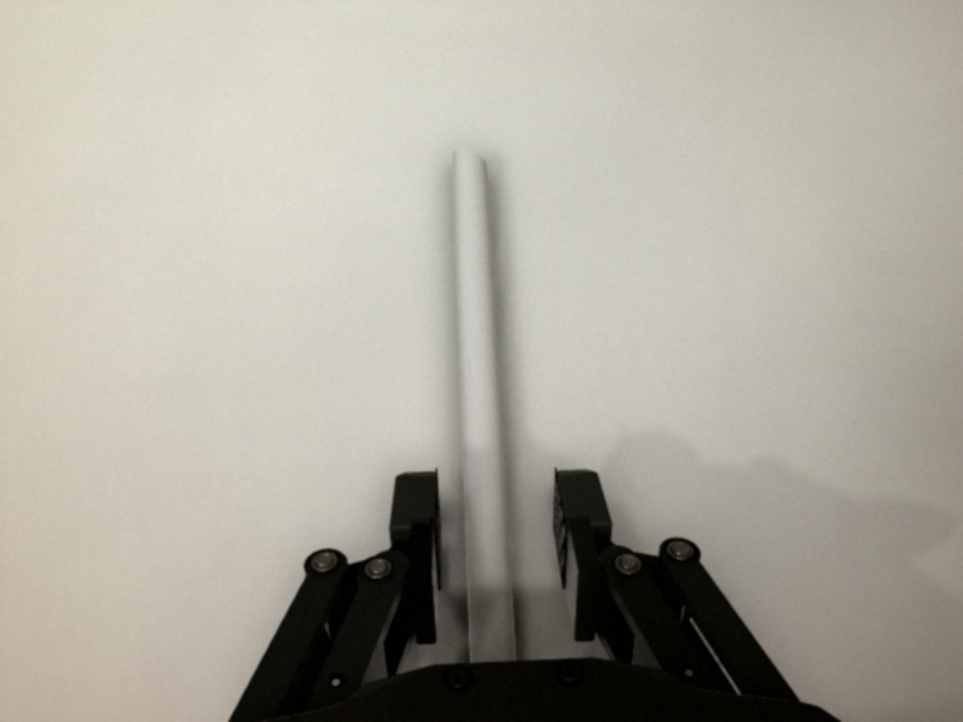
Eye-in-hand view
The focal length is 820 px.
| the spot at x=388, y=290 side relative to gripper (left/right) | left |
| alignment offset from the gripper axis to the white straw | left by 0.002 metres and up by 0.011 metres |
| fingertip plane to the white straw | 0.025 metres |
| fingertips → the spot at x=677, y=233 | 0.093 metres |
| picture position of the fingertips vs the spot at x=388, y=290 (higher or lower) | lower |
